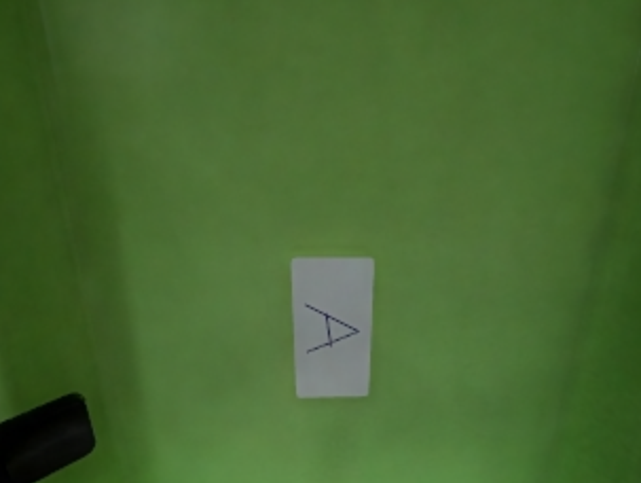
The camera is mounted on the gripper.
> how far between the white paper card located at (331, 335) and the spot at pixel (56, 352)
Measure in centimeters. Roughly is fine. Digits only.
12
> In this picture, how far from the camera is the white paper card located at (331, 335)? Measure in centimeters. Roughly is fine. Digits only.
20
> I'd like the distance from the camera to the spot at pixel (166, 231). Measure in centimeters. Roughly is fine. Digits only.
19
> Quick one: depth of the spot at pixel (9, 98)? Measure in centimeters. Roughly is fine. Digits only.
16
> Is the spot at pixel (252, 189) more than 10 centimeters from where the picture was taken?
yes
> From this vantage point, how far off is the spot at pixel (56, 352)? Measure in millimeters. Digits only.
184
